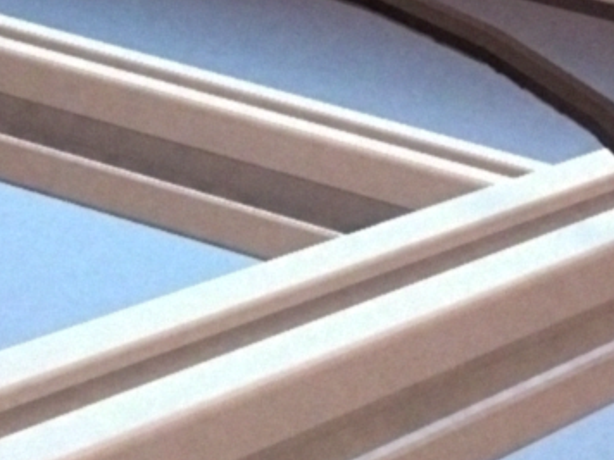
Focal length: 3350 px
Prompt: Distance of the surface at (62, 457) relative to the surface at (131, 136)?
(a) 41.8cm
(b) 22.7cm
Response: (b)

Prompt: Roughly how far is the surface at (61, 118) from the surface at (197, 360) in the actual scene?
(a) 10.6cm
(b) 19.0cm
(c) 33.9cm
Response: (b)

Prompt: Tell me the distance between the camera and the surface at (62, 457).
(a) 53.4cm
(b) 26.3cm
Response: (b)

